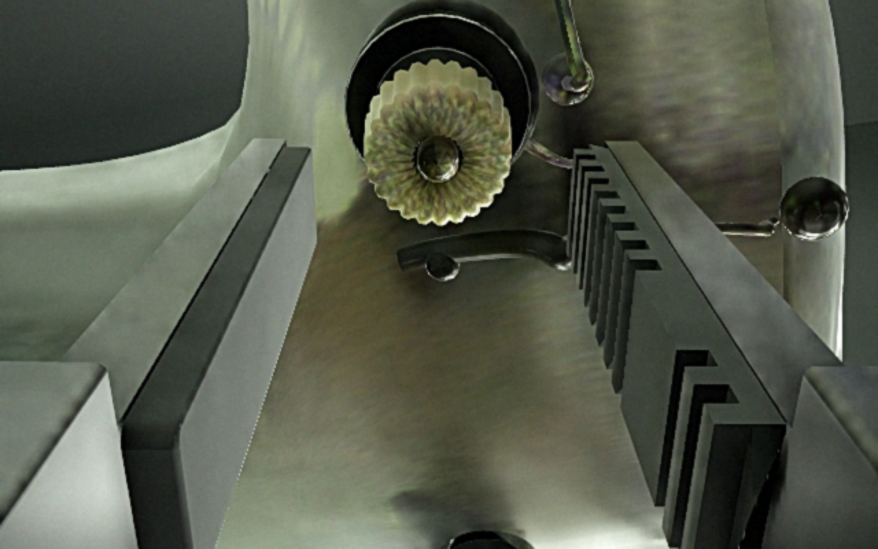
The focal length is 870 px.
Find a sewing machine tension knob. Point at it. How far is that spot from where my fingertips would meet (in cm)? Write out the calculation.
Where the fingertips would meet: pixel (445, 195), depth ≈ 9.7 cm
Sewing machine tension knob: pixel (467, 106), depth ≈ 9.6 cm
Ahead = object depth − fingertip depth = 9.6 − 9.7 = -0.1 cm
Right of the fingertips ≈ 0.2 cm
Down from the fingertips ≈ -1.0 cm
Straight-line distance = √(ahead² + right² + down²) = √((-0.1)² + 0.2² + (-1.0)²) = 1.0 cm
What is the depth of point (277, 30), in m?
0.134
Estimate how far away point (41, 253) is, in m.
0.148
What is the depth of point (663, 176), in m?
0.084
